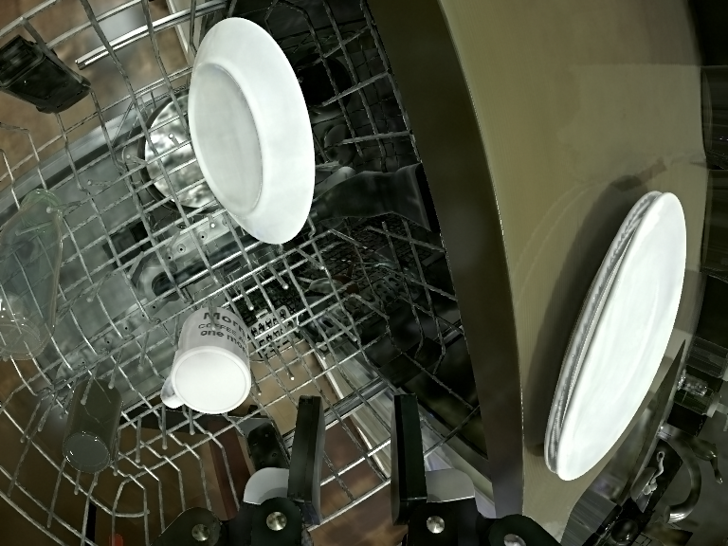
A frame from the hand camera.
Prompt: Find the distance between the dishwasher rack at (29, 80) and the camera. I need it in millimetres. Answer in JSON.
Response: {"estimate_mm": 162}

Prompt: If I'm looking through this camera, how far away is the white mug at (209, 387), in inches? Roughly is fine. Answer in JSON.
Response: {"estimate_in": 12}

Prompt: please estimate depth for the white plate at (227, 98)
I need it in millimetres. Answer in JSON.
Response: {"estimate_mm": 232}

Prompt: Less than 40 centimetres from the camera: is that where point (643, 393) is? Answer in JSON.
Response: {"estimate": true}

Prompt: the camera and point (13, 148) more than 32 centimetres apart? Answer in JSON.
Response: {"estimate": true}

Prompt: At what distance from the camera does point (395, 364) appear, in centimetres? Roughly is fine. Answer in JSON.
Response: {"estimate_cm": 49}

